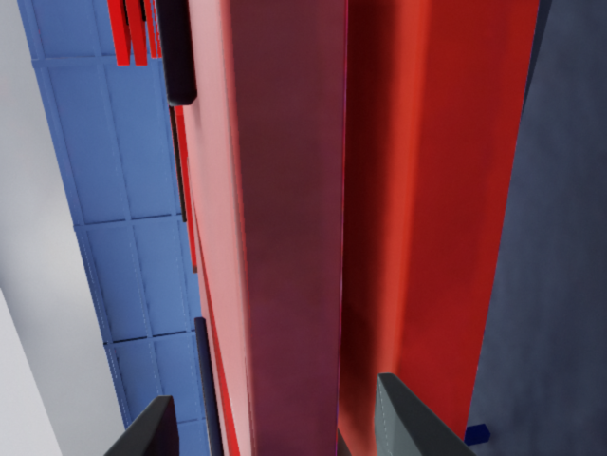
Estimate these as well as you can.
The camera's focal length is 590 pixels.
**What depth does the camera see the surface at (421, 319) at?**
11.8 cm

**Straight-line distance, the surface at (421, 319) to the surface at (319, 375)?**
2.6 cm

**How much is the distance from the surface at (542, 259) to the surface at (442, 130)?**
149.0 cm

